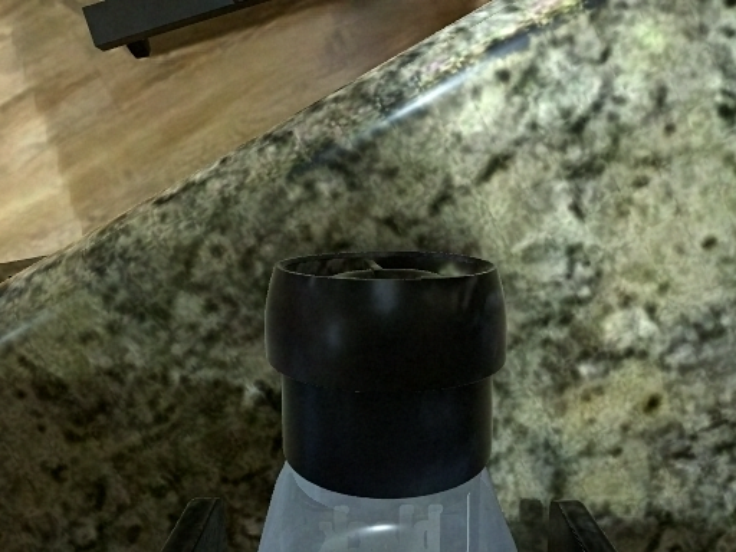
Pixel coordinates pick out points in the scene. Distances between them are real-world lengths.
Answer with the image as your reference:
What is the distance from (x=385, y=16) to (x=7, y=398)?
102.0 centimetres

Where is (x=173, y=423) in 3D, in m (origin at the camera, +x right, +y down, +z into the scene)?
(-0.056, 0.042, 0.147)

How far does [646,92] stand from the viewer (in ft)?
0.439

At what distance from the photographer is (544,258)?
140 millimetres

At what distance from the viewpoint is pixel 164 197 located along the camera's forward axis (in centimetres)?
14.5

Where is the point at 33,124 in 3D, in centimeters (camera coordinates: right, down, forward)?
(-67.0, -30.4, 102.5)

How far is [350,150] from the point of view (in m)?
0.136

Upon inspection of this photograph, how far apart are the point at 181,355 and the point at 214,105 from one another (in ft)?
3.225

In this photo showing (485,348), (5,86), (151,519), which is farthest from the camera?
(5,86)

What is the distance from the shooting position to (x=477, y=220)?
139mm

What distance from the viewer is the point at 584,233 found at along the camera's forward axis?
0.457 feet

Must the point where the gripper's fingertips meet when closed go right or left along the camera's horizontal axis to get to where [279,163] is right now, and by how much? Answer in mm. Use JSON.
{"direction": "left", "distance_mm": 28}

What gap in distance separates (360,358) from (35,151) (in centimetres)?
118.9

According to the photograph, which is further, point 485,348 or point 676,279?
point 676,279

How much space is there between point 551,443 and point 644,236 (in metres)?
0.064

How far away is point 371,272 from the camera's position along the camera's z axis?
0.122 meters

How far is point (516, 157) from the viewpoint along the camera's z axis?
13.6 cm

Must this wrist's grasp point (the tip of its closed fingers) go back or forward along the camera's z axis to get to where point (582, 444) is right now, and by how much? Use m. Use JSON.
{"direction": "forward", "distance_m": 0.023}

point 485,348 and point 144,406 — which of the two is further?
point 144,406

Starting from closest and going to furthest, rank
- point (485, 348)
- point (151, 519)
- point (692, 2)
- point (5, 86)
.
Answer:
point (485, 348), point (692, 2), point (151, 519), point (5, 86)

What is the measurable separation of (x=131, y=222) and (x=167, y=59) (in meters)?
1.012

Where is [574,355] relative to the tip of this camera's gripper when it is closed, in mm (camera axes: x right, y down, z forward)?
(54, -35, 20)

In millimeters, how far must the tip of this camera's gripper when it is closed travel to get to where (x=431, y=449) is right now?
40

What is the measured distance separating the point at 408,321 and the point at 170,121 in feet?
3.508

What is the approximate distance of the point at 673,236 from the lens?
0.139 m

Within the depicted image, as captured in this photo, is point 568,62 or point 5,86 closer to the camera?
point 568,62

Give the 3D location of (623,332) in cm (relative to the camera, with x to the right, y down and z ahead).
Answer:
(7.1, 1.6, 14.3)
